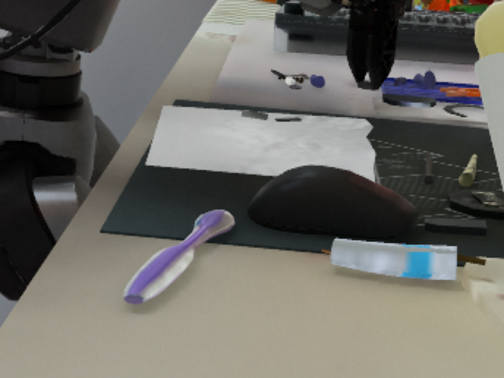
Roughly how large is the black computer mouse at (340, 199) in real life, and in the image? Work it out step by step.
Physical size ≈ 11.3 cm
Endpoints: (258, 192), (413, 206)
Size in pixels = √((413 - 258)² + (206 - 192)²) = 156 px
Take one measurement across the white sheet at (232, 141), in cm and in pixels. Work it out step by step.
Physical size ≈ 18.6 cm
Endpoints: (154, 136), (374, 151)
Size in pixels = √((374 - 154)² + (151 - 136)²) = 221 px
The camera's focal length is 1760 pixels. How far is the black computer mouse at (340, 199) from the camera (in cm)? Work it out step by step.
Distance = focal length × physical size / size in pixels = 1760 × 11.3 / 156 = 127.5 cm
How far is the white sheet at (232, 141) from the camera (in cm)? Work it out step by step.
Distance = focal length × physical size / size in pixels = 1760 × 18.6 / 221 = 148.1 cm
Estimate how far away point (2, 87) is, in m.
1.591
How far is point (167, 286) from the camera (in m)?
1.116
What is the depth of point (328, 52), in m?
1.857
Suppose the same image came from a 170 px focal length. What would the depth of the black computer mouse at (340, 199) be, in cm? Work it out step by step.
Distance = focal length × physical size / size in pixels = 170 × 11.3 / 156 = 12.3 cm
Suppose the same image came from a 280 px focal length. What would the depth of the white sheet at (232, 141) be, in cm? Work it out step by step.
Distance = focal length × physical size / size in pixels = 280 × 18.6 / 221 = 23.6 cm
